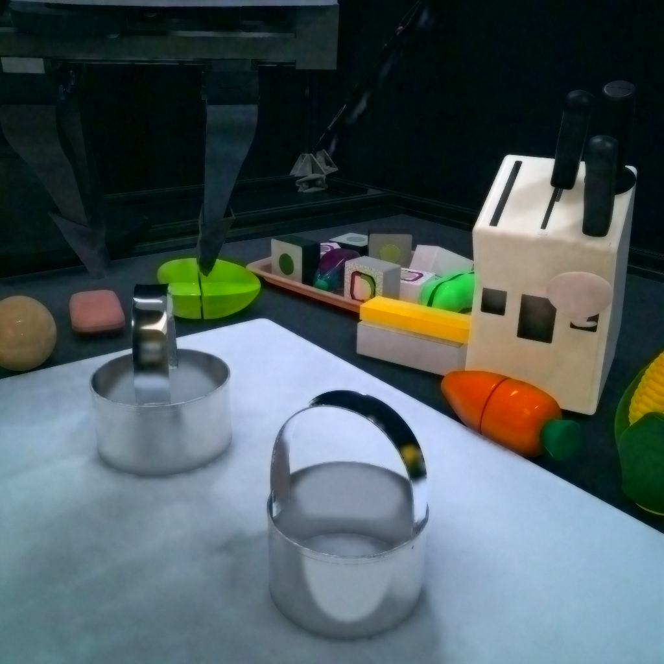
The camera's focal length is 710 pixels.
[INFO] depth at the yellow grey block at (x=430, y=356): 44 centimetres
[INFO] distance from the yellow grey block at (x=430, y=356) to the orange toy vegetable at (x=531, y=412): 11 centimetres
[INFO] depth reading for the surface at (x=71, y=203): 28 centimetres
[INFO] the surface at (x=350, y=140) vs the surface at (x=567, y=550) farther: The surface at (x=350, y=140)
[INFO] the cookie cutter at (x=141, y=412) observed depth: 30 centimetres
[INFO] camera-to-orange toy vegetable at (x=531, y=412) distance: 34 centimetres
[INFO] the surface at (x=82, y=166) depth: 30 centimetres
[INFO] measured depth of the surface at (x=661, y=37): 61 centimetres
